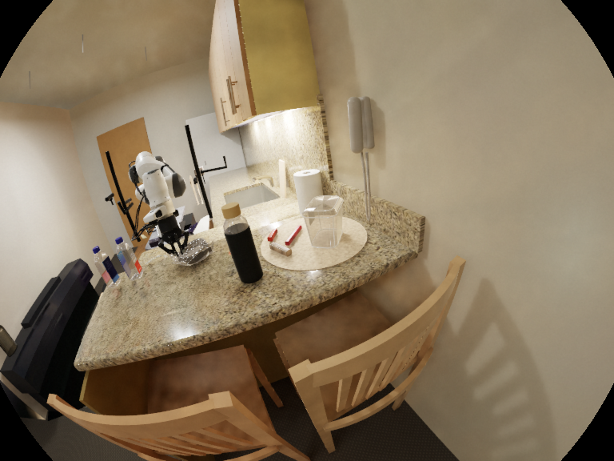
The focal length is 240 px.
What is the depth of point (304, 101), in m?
0.896
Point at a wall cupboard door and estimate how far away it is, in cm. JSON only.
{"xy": [241, 48], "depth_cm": 70.9}
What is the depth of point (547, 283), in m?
0.295
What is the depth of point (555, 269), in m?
0.275
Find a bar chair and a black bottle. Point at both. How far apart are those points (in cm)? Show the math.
Bar chair: at (321, 356), depth ~ 74.9 cm
Black bottle: at (240, 252), depth ~ 60.9 cm
Gap in the image plane ~ 44.7 cm
Depth gap = 74.9 - 60.9 = 14.0 cm
Straight-line distance = sqrt(gap in the image plane**2 + depth gap**2) = sqrt(44.7**2 + 14.0**2) = 46.8 cm
